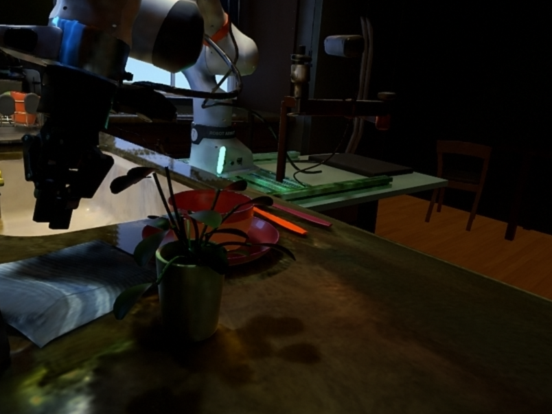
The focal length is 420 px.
Prompt: Give me the depth of the plant near (205, 266).
Response: about 358 mm

Prompt: Give me the depth of the spot at pixel (116, 188).
Response: about 396 mm

Prompt: Give me the depth of the spot at pixel (99, 75).
Response: about 463 mm

